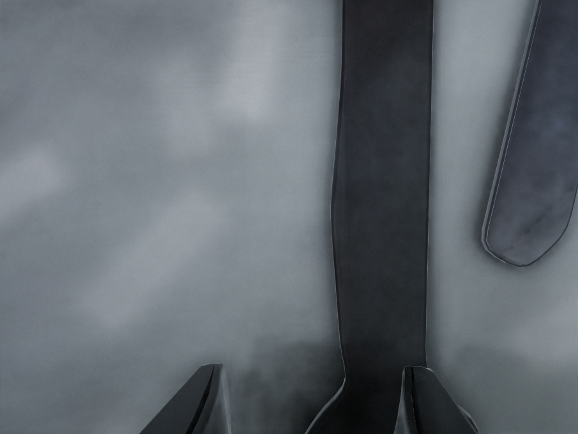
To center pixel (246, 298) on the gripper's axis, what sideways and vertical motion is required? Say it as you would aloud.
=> One centimetre to the left and zero centimetres up.
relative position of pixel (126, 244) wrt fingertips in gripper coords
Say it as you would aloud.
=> Three centimetres to the left, one centimetre up and three centimetres forward.
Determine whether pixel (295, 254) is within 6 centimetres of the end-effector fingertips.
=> Yes.
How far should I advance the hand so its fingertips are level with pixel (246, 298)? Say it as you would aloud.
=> Two centimetres.
